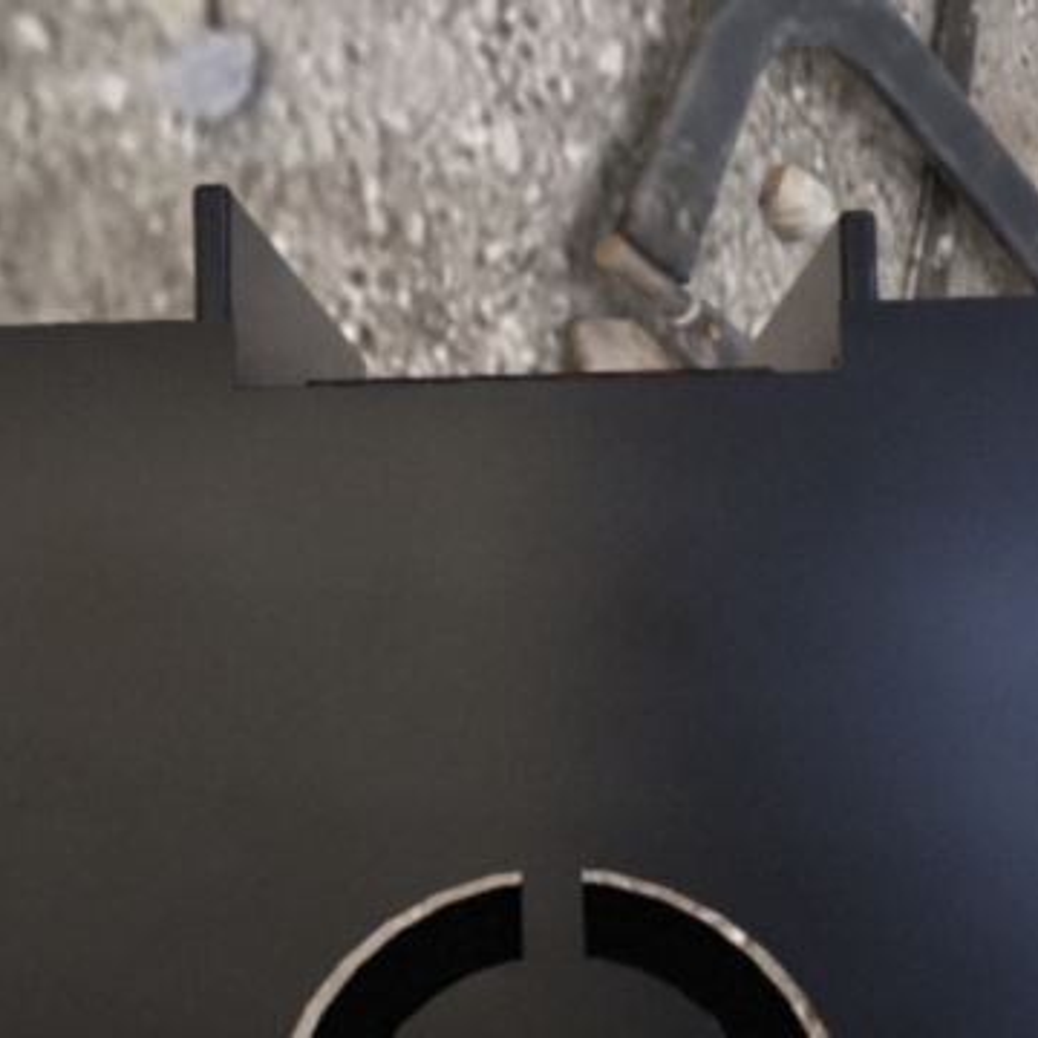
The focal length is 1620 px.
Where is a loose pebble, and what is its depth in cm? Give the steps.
Position in the image: (805, 217)
Edge pixels: (777, 164), (813, 236)
Apparent size = √((813 − 777)² + (236 − 164)²) = 80 px
True size ≈ 1.7 cm
Depth = focal length × true size / apparent size = 1620 × 1.7 / 80 = 34.4 cm
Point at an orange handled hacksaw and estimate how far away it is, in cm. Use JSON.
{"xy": [704, 335], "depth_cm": 29.6}
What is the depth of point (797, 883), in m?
0.060
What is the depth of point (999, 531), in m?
0.060
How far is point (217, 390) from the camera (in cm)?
6.1
